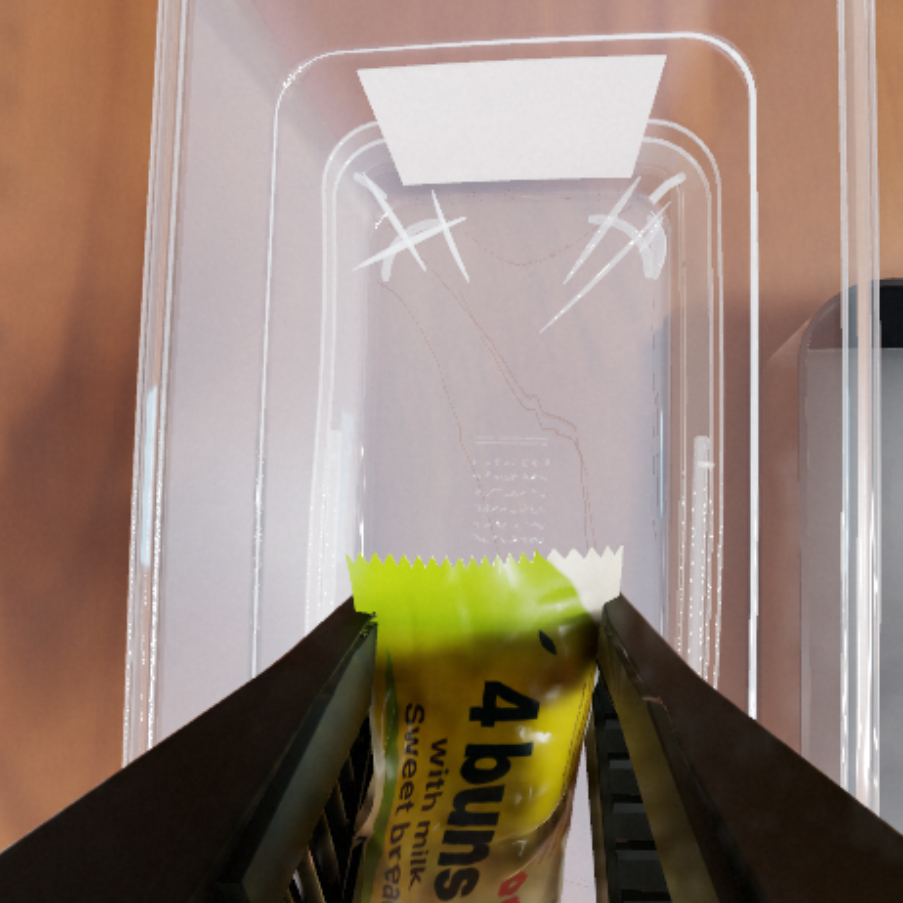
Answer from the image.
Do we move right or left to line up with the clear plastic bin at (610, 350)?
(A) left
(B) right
(B)
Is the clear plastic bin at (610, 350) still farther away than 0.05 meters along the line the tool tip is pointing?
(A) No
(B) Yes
(B)
